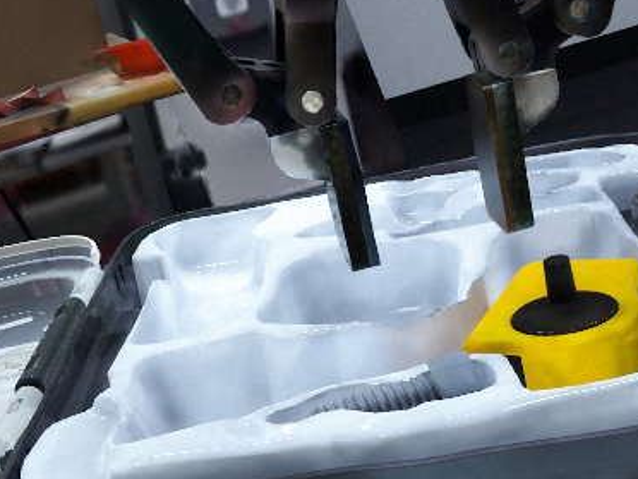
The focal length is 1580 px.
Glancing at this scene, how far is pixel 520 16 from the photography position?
1.221ft

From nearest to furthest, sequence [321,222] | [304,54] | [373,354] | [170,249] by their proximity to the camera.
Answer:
[304,54], [373,354], [321,222], [170,249]

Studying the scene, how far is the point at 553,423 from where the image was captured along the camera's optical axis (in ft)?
1.250

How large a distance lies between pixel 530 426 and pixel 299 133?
9.0 centimetres

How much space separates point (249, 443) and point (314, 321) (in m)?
0.152

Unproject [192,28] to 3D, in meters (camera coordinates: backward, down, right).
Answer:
(-0.362, -0.048, -0.029)

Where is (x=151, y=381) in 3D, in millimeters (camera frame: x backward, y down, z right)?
(-473, 43, -50)

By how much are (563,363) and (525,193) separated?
0.208ft

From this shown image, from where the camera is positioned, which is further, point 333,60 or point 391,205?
point 391,205

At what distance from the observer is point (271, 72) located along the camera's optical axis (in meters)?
0.373

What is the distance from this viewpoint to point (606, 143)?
25.21 inches

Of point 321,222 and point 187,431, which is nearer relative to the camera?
point 187,431

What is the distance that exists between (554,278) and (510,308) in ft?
0.055

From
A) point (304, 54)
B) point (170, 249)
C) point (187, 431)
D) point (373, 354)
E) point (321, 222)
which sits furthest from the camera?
point (170, 249)

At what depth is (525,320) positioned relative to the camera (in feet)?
1.460

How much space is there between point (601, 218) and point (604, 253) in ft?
0.038

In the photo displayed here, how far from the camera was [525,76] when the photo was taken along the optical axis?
0.381m

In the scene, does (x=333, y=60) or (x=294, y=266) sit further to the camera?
(x=294, y=266)

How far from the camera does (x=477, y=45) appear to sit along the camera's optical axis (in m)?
0.374

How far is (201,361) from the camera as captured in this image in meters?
0.475

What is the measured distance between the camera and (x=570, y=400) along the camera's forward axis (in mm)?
380

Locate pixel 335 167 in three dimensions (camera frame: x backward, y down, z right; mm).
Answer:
(-377, -17, 4)

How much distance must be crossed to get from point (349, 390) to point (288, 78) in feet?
0.293
